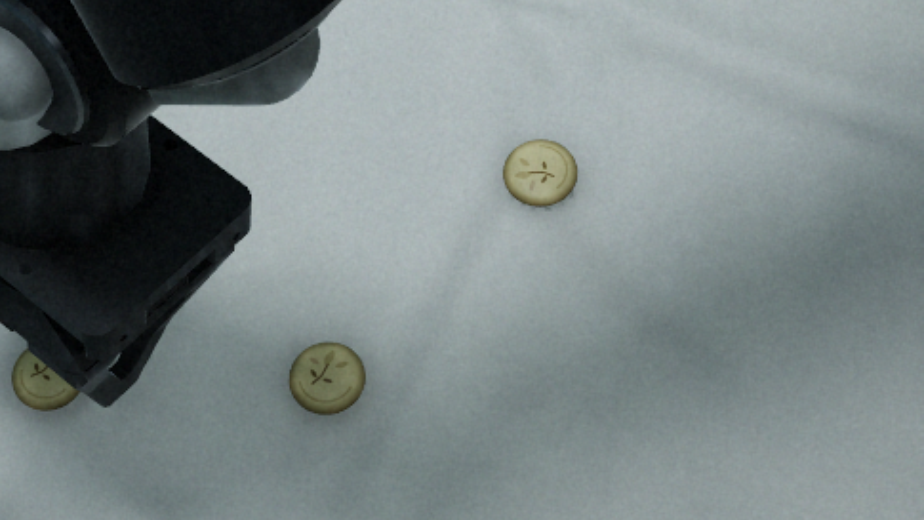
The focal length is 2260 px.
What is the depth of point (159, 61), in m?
0.480
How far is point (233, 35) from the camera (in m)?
0.474
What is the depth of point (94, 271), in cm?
61.6
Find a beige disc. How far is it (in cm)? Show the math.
Pixel: (324, 374)
Edge pixels: (290, 378), (365, 378)
Apparent size = 365 − 290 = 75 px
Physical size ≈ 2.5 cm
Depth = focal length × physical size ÷ apparent size = 2260 × 2.5 ÷ 75 = 75.3 cm
